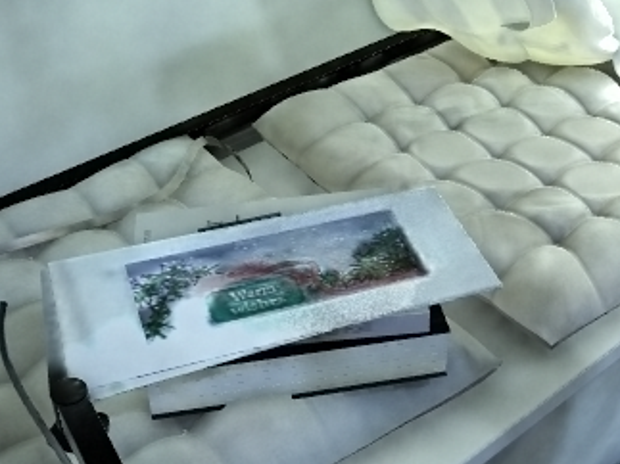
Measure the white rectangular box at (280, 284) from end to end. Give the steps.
Actual size ≈ 31.0 cm
Endpoints: (46, 337), (472, 241)
Apparent size = √((472 - 46)² + (337 - 241)²) = 437 px
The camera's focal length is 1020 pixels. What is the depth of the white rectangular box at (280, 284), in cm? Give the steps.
Depth = focal length · actual size / apparent size = 1020 · 31.0 / 437 = 72.4 cm
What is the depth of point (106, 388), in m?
0.652
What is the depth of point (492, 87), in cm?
111.8
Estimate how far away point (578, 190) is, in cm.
96.3
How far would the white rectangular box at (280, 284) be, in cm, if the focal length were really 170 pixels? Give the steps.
Depth = focal length · actual size / apparent size = 170 · 31.0 / 437 = 12.1 cm
